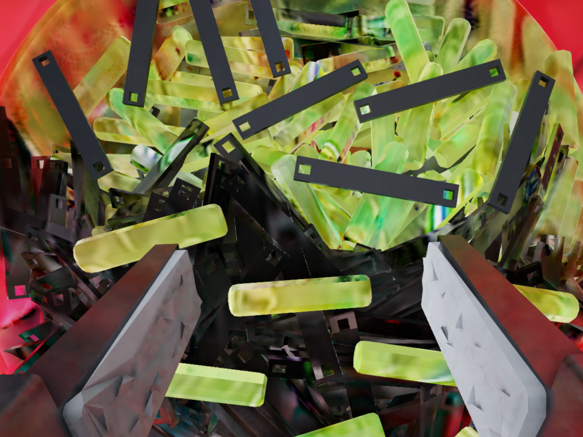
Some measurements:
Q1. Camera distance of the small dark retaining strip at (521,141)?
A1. about 124 mm

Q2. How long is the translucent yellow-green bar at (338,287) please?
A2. about 38 mm

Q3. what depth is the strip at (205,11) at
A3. about 144 mm

